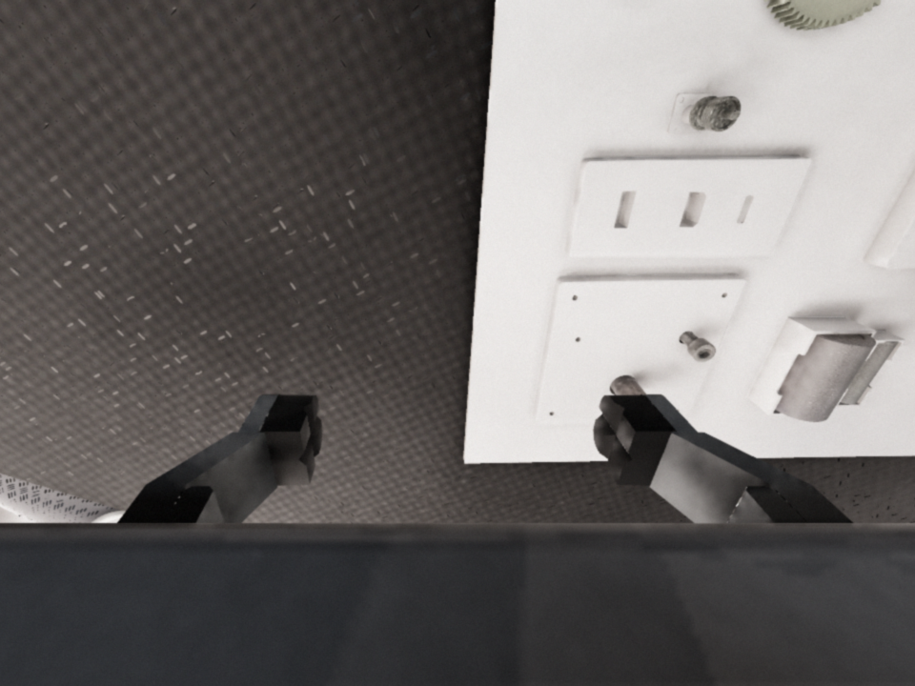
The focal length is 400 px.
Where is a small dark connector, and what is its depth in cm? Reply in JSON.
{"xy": [710, 112], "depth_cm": 17.6}
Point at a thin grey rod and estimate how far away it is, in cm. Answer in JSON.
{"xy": [880, 354], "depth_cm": 25.7}
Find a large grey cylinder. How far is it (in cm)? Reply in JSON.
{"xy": [839, 359], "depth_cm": 23.9}
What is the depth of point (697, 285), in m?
0.24
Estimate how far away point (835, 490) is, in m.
0.35
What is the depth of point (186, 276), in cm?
24.6
